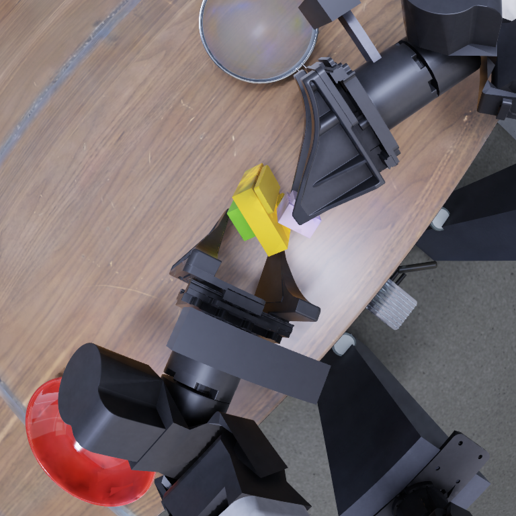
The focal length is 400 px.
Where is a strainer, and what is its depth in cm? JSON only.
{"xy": [242, 52], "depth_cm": 44.0}
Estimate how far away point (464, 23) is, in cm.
21.4
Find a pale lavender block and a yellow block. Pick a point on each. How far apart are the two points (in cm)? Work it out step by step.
Pale lavender block: at (281, 215), depth ≈ 33.1 cm
Yellow block: at (247, 199), depth ≈ 32.9 cm
Offset in the image plane ≈ 3.2 cm
Depth offset = 33.1 − 32.9 = 0.2 cm
Distance = √(offset in the image plane² + depth offset²) = √(3.2² + 0.2²) = 3.2 cm
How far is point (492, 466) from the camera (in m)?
1.089
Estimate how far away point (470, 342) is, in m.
1.175
